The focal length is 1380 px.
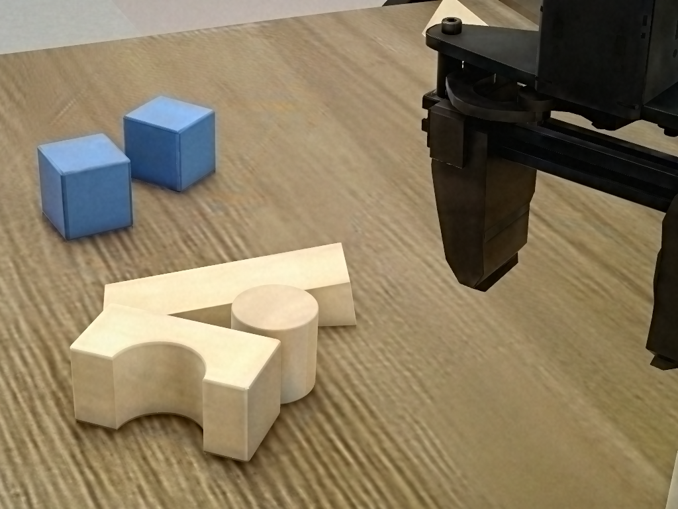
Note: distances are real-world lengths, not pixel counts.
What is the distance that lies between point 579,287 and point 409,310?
6.9 cm

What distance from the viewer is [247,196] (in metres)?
0.59

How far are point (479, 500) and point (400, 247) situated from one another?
15.6cm

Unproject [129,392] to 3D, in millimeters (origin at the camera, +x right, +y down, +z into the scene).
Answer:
(-67, 44, 441)

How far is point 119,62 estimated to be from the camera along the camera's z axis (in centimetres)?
71.3

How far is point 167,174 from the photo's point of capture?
1.923 feet

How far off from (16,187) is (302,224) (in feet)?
0.41

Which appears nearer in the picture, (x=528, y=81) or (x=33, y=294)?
(x=528, y=81)

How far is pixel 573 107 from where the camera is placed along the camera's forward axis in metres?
0.34

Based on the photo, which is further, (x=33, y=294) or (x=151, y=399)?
(x=33, y=294)

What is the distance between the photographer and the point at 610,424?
455 mm

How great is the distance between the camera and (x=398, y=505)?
0.42 metres

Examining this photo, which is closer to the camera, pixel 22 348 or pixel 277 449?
pixel 277 449

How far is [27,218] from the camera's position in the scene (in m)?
0.56

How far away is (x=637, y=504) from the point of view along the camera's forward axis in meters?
0.42

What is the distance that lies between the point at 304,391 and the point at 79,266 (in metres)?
0.12

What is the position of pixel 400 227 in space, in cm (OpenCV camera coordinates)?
(2.5, -1.1, 56.8)
